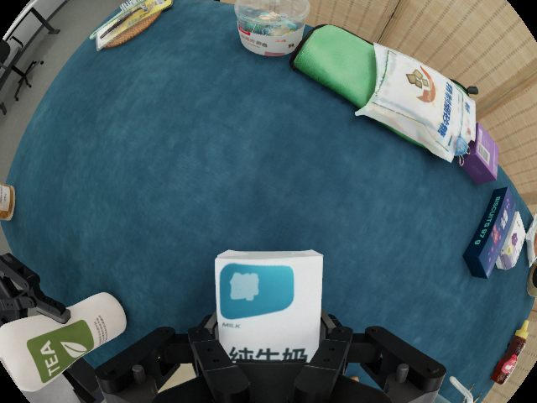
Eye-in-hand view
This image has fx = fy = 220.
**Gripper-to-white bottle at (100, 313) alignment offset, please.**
left: 20.1 centimeters / down: 3.9 centimeters

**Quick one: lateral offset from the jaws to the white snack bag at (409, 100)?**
right: 17.2 centimeters

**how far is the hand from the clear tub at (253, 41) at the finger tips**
32.8 centimeters

